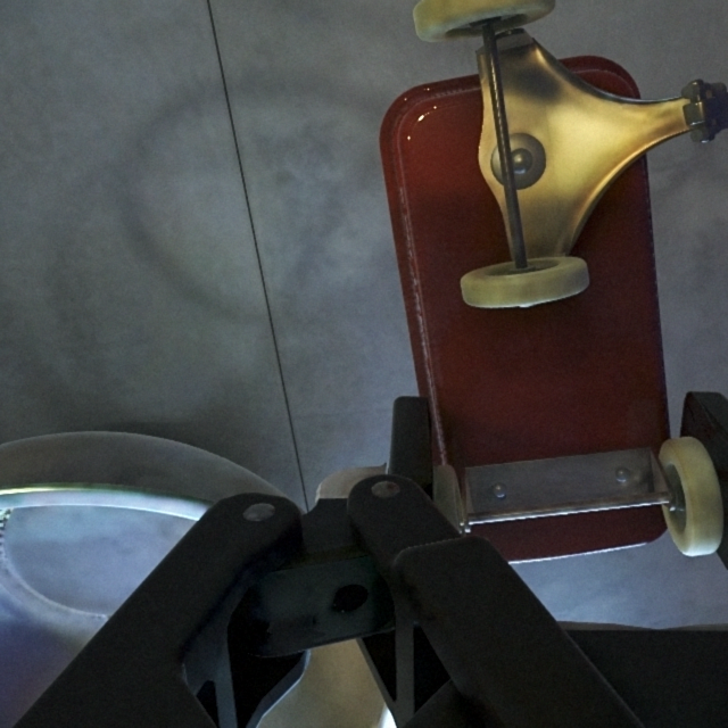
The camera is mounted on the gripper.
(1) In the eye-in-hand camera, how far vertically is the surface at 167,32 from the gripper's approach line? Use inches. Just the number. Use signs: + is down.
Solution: -3.2
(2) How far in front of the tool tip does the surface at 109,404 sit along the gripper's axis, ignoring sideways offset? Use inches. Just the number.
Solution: 3.8
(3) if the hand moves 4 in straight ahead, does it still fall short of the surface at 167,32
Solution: No.
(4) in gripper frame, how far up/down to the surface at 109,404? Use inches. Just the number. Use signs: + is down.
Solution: 1.3
